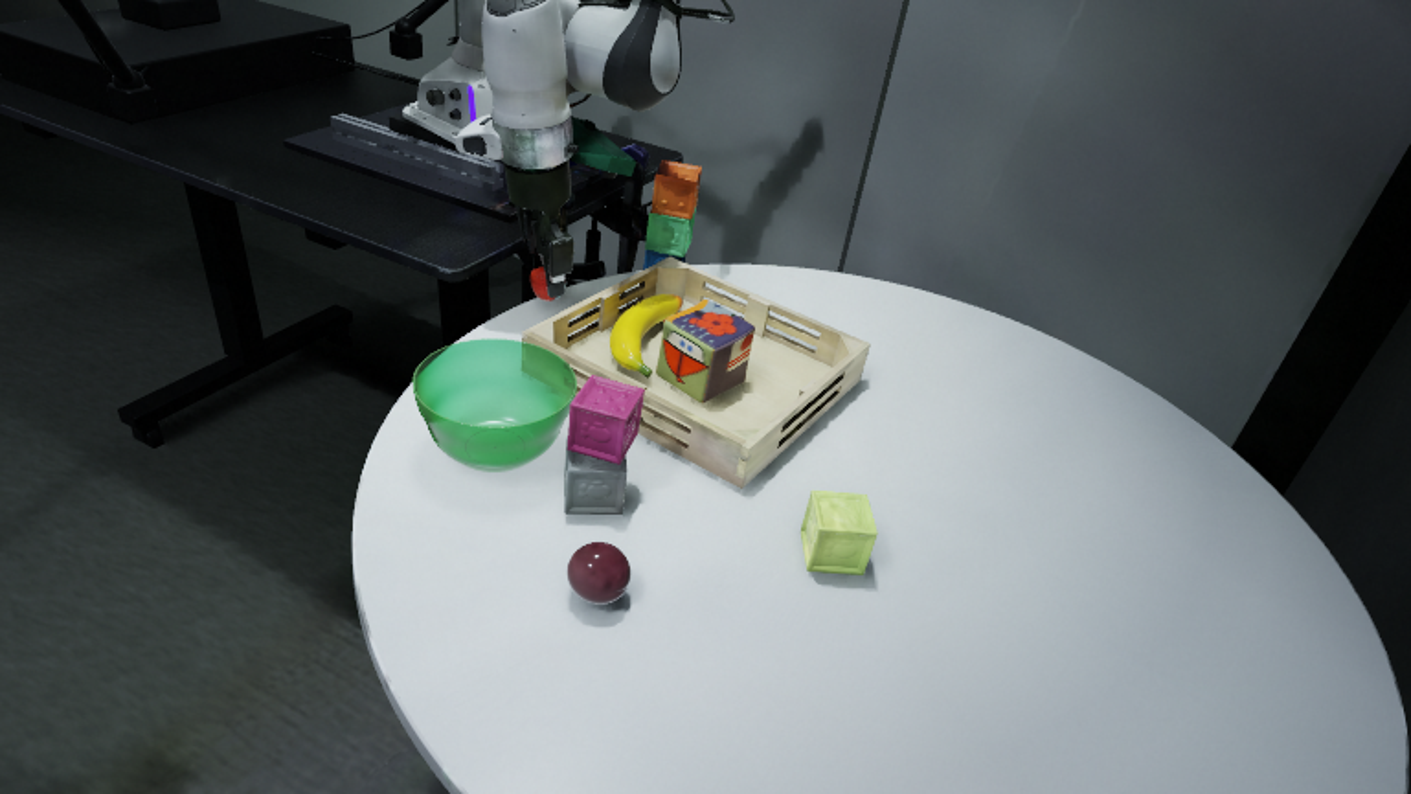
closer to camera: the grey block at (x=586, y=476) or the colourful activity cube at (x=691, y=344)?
The grey block.
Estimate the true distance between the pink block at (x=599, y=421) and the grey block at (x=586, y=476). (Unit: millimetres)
Around 54 millimetres.
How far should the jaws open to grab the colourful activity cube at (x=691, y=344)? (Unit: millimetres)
Around 103 millimetres.
